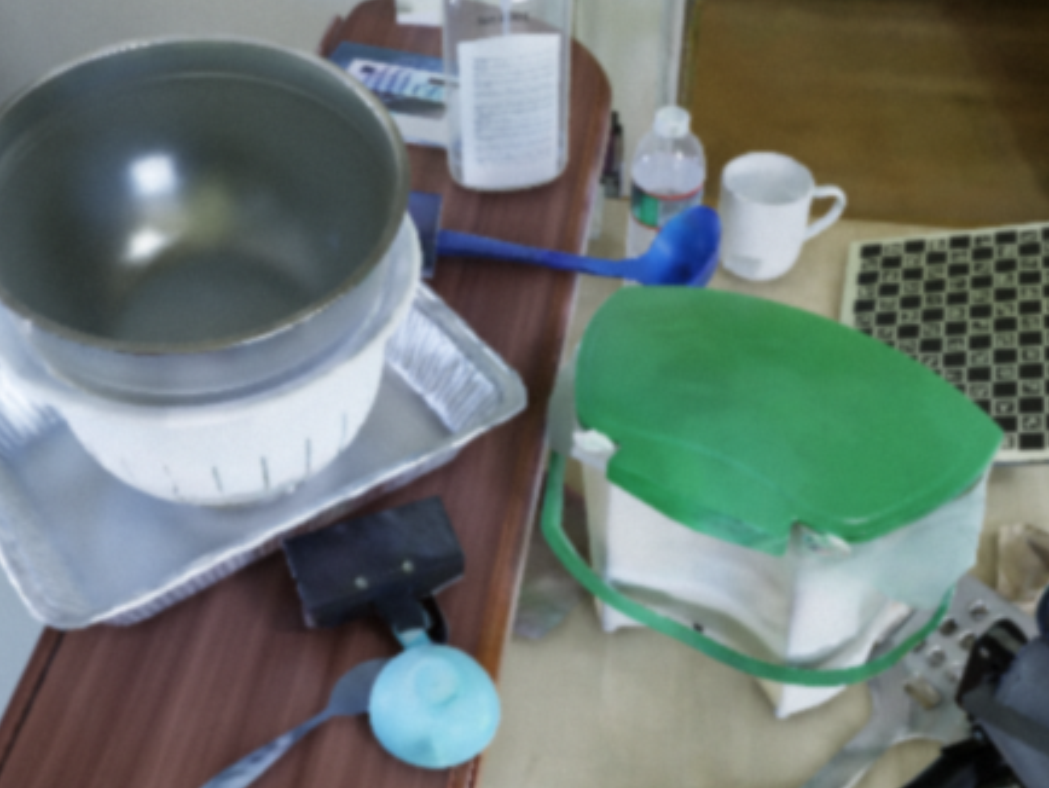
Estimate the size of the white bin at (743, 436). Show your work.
True size ≈ 28.4 cm
Edge pixels: (554, 391), (954, 591)
Size in the image = √((954 - 554)² + (591 - 391)²) = 447 px
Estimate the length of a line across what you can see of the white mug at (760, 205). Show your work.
True size ≈ 10.2 cm
Edge pixels: (723, 170), (802, 245)
Size in the image = √((802 - 723)² + (245 - 170)²) = 109 px
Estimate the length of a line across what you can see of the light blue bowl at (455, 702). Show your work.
True size ≈ 15.6 cm
Edge pixels: (364, 517), (437, 768)
Size in the image = √((437 - 364)² + (768 - 517)²) = 261 px
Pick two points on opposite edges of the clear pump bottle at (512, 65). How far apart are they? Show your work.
True size ≈ 9.8 cm
Edge pixels: (444, 65), (569, 65)
Size in the image = 569 - 444 = 125 px
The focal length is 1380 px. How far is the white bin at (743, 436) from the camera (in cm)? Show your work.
Distance from the camera = focal length · true size / size in the image = 1380 · 28.4 / 447 = 87.7 cm
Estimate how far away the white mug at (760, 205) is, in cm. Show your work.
Distance from the camera = focal length · true size / size in the image = 1380 · 10.2 / 109 = 129.1 cm
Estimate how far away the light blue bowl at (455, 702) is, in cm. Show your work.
Distance from the camera = focal length · true size / size in the image = 1380 · 15.6 / 261 = 82.5 cm
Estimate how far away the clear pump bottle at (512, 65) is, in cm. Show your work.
Distance from the camera = focal length · true size / size in the image = 1380 · 9.8 / 125 = 108.2 cm
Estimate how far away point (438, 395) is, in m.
0.962
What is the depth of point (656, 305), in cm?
95.1
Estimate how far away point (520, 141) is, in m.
1.107
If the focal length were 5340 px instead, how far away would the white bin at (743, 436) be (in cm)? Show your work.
Distance from the camera = focal length · true size / size in the image = 5340 · 28.4 / 447 = 339.3 cm
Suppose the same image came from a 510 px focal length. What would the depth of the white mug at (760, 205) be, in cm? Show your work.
Distance from the camera = focal length · true size / size in the image = 510 · 10.2 / 109 = 47.7 cm
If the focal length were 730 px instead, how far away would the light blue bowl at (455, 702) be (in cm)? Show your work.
Distance from the camera = focal length · true size / size in the image = 730 · 15.6 / 261 = 43.6 cm
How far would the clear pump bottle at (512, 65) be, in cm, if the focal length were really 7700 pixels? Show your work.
Distance from the camera = focal length · true size / size in the image = 7700 · 9.8 / 125 = 603.7 cm
